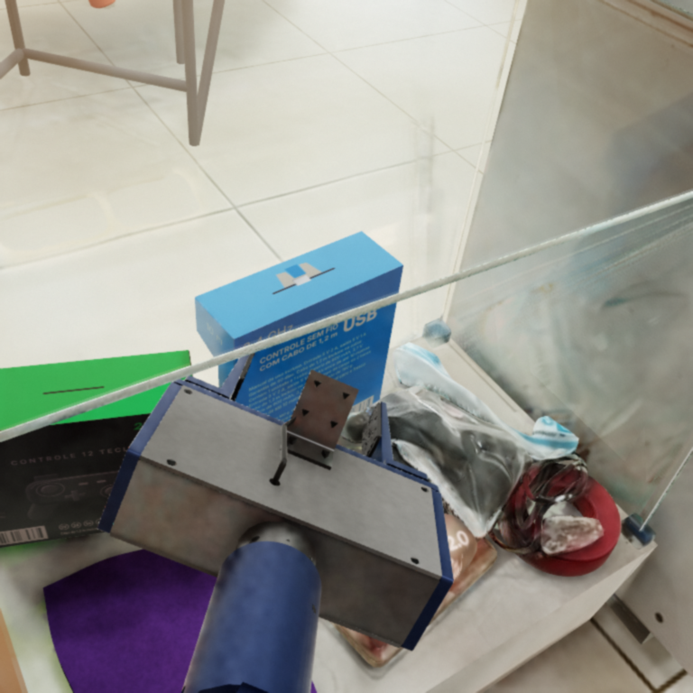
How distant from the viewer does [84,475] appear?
1.938 ft

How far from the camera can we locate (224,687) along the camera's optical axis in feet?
0.802

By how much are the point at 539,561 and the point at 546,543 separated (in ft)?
0.102

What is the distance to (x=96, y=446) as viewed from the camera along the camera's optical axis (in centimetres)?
57.1

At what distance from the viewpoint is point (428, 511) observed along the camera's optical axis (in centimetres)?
39.2

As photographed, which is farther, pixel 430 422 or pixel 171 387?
pixel 430 422

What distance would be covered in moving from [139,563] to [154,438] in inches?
12.57

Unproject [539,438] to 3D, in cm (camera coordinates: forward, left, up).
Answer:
(72.8, -18.0, -8.6)

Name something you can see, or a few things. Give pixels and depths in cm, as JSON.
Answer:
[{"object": "black cable", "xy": [541, 498], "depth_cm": 65.9}]

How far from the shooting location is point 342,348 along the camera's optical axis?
0.666 metres

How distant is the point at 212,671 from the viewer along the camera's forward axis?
25.1 centimetres

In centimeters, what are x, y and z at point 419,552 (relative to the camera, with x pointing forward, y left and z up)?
(35.4, -3.3, -9.4)

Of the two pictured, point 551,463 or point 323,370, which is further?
point 551,463

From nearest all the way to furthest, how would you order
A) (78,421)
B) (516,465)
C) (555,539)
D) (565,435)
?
(78,421) → (555,539) → (516,465) → (565,435)

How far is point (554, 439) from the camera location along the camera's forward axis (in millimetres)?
724

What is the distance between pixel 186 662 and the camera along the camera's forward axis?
0.569 meters

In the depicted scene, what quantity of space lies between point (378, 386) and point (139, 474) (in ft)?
1.414

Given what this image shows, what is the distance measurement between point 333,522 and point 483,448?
0.353 metres
